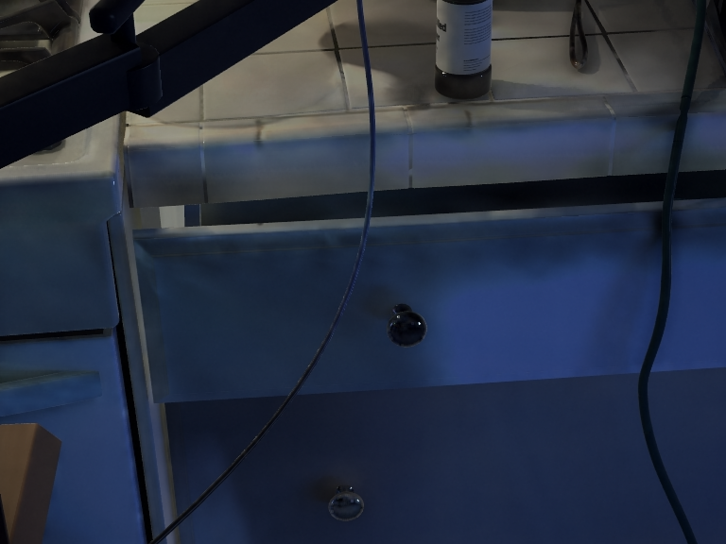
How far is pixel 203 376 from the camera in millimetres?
1184

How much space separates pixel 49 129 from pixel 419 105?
0.651 metres

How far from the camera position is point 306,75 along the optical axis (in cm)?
122.4

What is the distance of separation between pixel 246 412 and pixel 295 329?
162 millimetres

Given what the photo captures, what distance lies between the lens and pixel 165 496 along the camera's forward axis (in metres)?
1.310

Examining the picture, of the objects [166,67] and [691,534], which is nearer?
[166,67]

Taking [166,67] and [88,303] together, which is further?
[88,303]

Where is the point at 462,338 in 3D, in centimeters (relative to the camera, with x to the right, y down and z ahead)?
(7.8, 5.2, 118.9)

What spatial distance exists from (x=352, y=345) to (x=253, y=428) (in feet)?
0.575

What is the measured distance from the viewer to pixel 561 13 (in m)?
1.314

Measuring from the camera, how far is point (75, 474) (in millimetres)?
1221

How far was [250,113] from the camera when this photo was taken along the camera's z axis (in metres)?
1.171

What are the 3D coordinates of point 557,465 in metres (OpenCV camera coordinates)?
(0.174, 0.173, 1.365)

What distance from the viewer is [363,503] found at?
134.5cm

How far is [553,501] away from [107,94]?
90.7 centimetres

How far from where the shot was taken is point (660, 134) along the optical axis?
3.818 feet

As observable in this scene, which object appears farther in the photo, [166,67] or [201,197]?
[201,197]
